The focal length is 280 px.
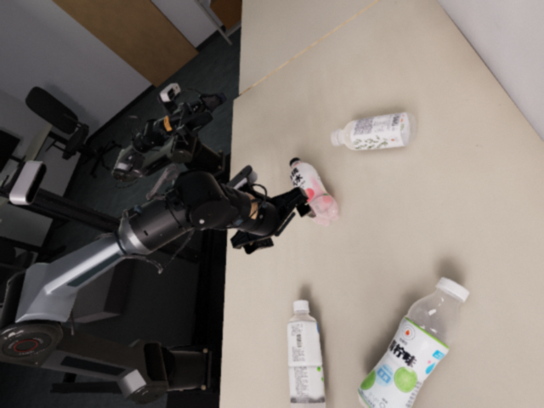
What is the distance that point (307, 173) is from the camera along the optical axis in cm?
65.7

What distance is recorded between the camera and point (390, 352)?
0.419 meters

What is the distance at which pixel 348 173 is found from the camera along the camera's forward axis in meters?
0.665

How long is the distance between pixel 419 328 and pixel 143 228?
39.8 centimetres

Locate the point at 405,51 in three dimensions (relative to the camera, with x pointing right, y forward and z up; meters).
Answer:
(0.344, 0.727, 0.395)

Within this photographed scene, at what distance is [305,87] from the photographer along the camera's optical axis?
903 millimetres

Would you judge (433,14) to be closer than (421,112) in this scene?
No

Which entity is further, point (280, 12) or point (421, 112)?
point (280, 12)

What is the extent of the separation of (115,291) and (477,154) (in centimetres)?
110.6

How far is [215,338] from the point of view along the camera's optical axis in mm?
762

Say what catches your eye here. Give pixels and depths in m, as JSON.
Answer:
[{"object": "small bottle", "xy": [384, 129], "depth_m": 0.585}]

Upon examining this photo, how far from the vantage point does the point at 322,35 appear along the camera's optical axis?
3.175ft

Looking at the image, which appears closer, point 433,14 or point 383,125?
point 383,125

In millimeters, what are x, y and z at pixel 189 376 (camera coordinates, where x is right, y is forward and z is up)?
(-173, 586, -361)

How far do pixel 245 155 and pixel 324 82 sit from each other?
1.099 feet

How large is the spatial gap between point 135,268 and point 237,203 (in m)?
0.850

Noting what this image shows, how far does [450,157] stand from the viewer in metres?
0.546

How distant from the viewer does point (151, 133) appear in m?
0.790
